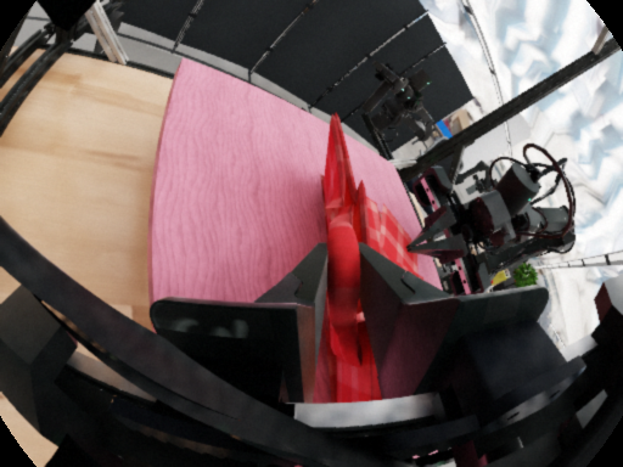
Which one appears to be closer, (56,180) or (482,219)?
(56,180)

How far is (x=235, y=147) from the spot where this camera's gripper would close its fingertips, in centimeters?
13.2

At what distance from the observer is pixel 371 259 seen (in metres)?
0.09

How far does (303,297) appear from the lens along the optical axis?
6.2 centimetres

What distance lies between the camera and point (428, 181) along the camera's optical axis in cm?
32.7

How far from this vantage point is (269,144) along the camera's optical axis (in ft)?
0.72

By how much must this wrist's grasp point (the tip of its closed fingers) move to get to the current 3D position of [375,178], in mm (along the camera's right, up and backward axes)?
(85, 95, -256)

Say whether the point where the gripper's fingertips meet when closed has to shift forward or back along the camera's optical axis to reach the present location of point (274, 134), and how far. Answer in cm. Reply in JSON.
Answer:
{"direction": "forward", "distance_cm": 12.1}

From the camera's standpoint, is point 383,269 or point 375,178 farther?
point 375,178

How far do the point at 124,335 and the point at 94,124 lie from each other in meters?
0.32

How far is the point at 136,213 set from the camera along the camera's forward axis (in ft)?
0.65

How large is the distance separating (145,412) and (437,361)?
56 mm

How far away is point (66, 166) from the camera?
0.15m

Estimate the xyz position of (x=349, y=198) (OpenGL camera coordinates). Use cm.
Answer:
(2.2, 2.0, -14.3)

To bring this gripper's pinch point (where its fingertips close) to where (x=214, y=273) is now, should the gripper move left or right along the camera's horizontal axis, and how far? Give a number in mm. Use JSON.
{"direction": "left", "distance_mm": 68}

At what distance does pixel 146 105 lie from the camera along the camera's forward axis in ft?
0.81

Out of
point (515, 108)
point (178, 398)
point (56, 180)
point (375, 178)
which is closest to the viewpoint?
point (178, 398)

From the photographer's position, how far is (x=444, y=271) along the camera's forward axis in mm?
675

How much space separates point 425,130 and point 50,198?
1.12 metres

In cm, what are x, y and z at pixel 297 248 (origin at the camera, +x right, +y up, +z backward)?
(-1.1, -1.2, -18.8)

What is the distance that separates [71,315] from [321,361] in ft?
0.56

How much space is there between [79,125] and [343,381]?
1.147 ft

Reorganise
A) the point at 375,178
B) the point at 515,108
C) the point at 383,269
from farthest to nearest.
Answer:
the point at 515,108 → the point at 375,178 → the point at 383,269

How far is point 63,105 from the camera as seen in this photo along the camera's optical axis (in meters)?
0.16

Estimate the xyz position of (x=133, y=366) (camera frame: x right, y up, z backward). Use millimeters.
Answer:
(-12, -9, -12)

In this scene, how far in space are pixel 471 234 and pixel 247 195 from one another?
27.3 cm

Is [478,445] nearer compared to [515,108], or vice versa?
[478,445]
